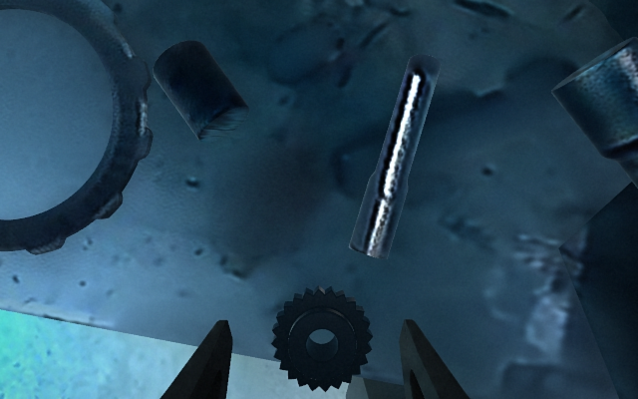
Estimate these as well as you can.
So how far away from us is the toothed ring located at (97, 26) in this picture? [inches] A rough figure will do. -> around 6 in
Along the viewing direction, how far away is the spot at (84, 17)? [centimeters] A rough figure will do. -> around 15 cm
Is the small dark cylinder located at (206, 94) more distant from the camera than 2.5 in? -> yes
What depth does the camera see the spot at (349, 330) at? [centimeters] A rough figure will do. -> around 13 cm
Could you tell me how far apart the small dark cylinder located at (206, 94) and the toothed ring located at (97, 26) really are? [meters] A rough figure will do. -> around 0.07 m
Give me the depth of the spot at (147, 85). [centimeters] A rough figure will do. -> around 15 cm
